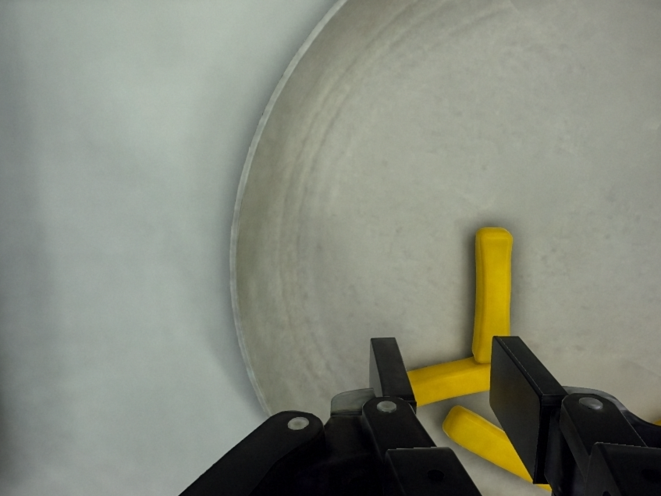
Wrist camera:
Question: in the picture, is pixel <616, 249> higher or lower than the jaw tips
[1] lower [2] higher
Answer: 2

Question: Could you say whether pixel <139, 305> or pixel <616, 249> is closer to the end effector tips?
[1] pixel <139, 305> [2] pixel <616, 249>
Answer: 2

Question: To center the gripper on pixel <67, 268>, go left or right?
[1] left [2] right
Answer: 1

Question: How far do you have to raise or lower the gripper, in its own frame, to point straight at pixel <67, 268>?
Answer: 0.8 cm up

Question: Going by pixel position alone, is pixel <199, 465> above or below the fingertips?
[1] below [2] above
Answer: 1

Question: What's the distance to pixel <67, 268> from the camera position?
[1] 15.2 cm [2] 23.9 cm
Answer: 2

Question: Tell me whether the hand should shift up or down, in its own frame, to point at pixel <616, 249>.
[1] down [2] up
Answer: 2

